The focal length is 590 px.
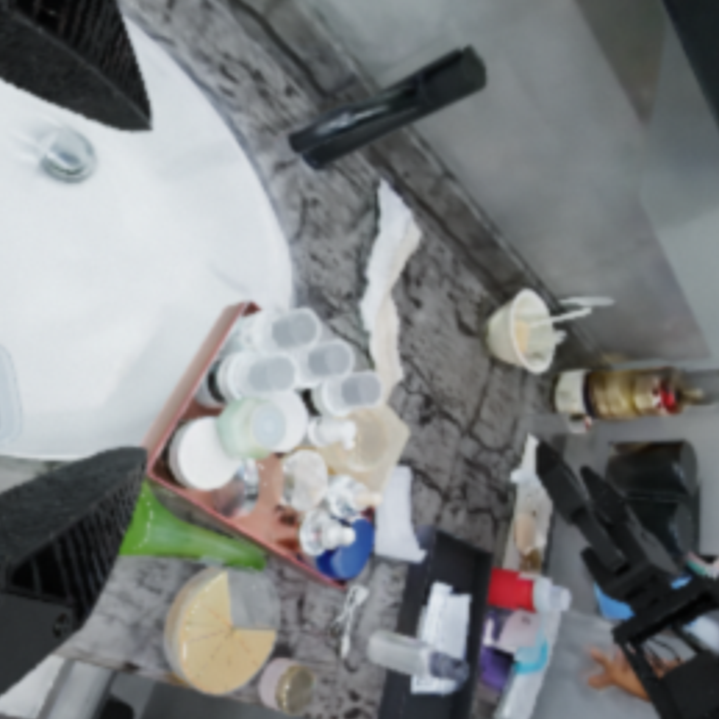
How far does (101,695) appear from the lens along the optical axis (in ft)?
2.413

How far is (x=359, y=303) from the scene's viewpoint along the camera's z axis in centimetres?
62.0

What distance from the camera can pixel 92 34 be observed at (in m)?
0.129

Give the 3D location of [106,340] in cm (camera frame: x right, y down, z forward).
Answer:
(-24.0, -2.6, 58.8)

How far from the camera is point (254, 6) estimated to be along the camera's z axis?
53.5 centimetres

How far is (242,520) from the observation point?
20.18 inches

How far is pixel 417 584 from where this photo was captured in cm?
63.4

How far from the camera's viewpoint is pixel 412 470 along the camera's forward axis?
672 millimetres

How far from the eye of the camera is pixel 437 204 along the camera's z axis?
0.693m

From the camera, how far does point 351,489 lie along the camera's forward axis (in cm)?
52.2

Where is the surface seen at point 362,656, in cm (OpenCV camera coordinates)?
(0.8, 27.6, 59.7)
